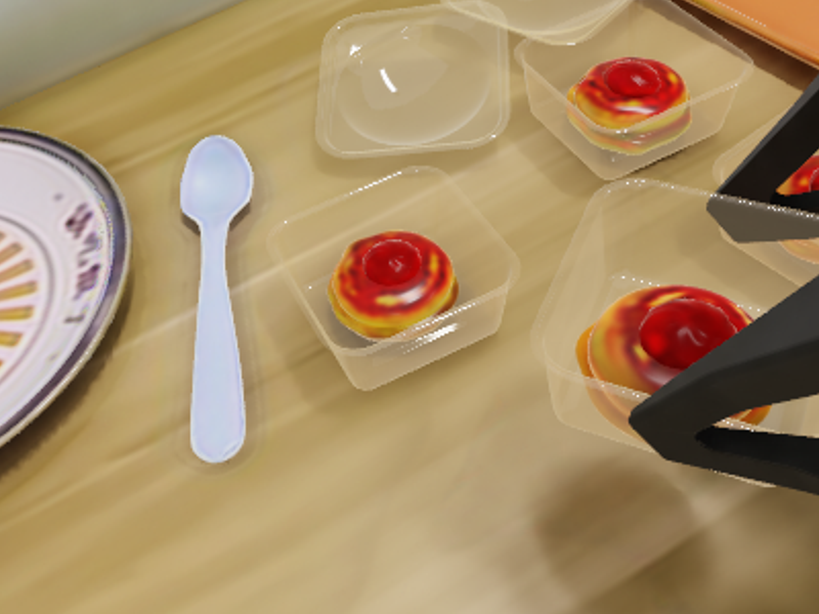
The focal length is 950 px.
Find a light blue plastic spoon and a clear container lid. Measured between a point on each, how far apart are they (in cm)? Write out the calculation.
Light blue plastic spoon: pixel (226, 177), depth ≈ 38.6 cm
Clear container lid: pixel (388, 97), depth ≈ 40.3 cm
Difference in the image plane ≈ 7.7 cm
Depth difference = 40.3 - 38.6 = 1.7 cm
Straight-line distance = sqrt(difference in the image plane^2 + depth difference^2) = sqrt(7.7^2 + 1.7^2) = 7.9 cm
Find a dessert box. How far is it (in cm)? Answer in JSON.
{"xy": [648, 17], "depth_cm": 38.2}
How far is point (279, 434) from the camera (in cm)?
30.8
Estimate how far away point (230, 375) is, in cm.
32.1
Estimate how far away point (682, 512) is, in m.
0.271
